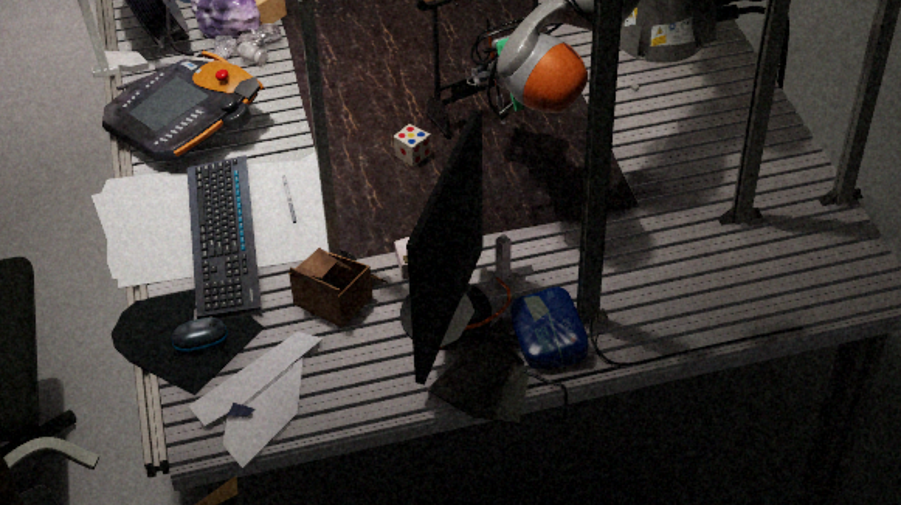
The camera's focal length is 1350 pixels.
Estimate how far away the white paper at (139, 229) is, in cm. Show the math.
Actual size: about 16.8 cm
Endpoints: (105, 234), (190, 223)
Size in pixels = sqrt((190 - 105)^2 + (234 - 223)^2) = 86 px
Depth = focal length * actual size / size in pixels = 1350 * 16.8 / 86 = 263.7 cm
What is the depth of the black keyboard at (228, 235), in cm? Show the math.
Actual size: about 12.6 cm
Endpoints: (191, 240), (253, 233)
Size in pixels = sqrt((253 - 191)^2 + (240 - 233)^2) = 62 px
Depth = focal length * actual size / size in pixels = 1350 * 12.6 / 62 = 274.4 cm
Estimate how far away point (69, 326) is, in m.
3.532
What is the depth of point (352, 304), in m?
2.493
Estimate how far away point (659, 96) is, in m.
2.950
